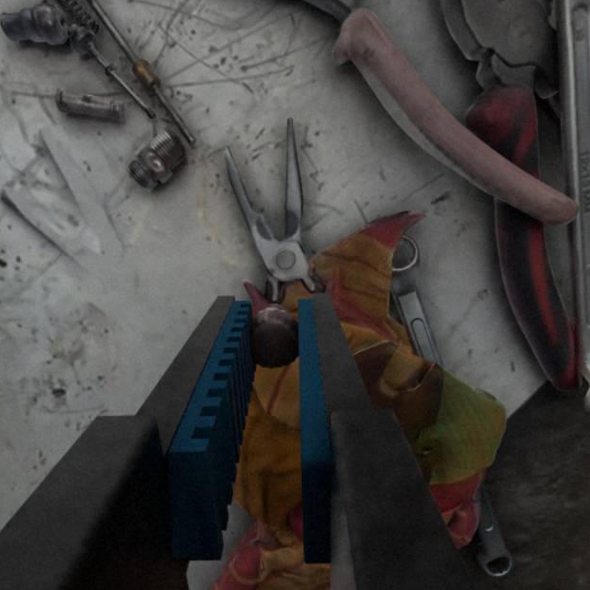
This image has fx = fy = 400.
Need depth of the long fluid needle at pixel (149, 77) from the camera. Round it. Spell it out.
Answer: Seven inches
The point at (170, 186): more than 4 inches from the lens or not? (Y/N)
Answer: Y
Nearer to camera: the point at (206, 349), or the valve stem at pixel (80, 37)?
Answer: The point at (206, 349)
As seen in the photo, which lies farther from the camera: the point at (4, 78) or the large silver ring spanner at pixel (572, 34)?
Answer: The point at (4, 78)
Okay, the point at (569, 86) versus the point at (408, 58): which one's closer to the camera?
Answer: The point at (569, 86)
